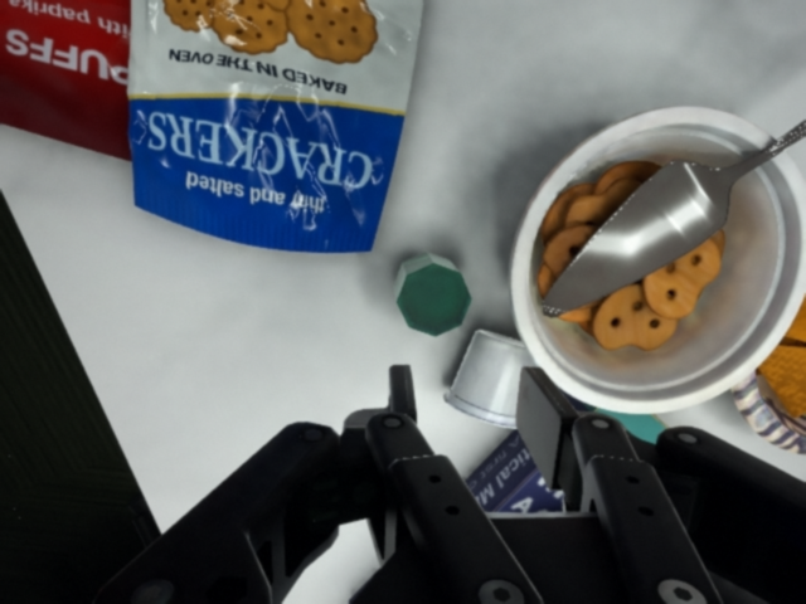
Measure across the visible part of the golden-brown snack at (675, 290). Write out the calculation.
Actual size ~ 4.8 cm
Opposite edges: (648, 307), (721, 263)
Size in the image = sqrt((721 - 648)**2 + (307 - 263)**2) = 85 px
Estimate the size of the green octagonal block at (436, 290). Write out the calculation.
Actual size ~ 3.7 cm
Opposite edges: (399, 308), (463, 279)
Size in the image = sqrt((463 - 399)**2 + (308 - 279)**2) = 70 px
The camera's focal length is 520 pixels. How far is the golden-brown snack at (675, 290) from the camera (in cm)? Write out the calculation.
Depth = focal length * actual size / size in the image = 520 * 4.8 / 85 = 29.4 cm
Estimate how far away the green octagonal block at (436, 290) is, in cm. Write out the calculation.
Depth = focal length * actual size / size in the image = 520 * 3.7 / 70 = 27.5 cm
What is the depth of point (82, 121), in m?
0.263
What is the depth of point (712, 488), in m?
0.123
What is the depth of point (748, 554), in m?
0.106
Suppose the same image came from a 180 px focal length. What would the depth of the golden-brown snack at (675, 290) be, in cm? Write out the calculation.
Depth = focal length * actual size / size in the image = 180 * 4.8 / 85 = 10.2 cm
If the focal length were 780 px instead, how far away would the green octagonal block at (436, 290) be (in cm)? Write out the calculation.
Depth = focal length * actual size / size in the image = 780 * 3.7 / 70 = 41.2 cm
